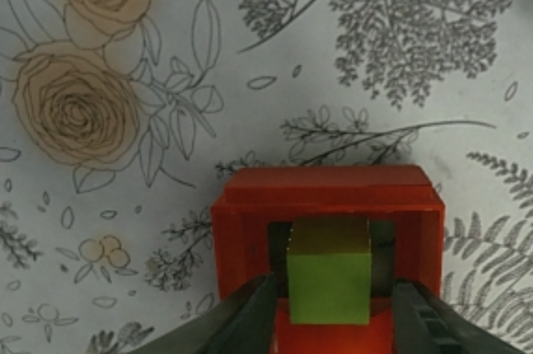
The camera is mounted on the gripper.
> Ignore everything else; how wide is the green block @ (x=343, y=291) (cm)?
2.5
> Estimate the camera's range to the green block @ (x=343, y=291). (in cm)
14.7
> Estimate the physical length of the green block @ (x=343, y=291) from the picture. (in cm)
3.5
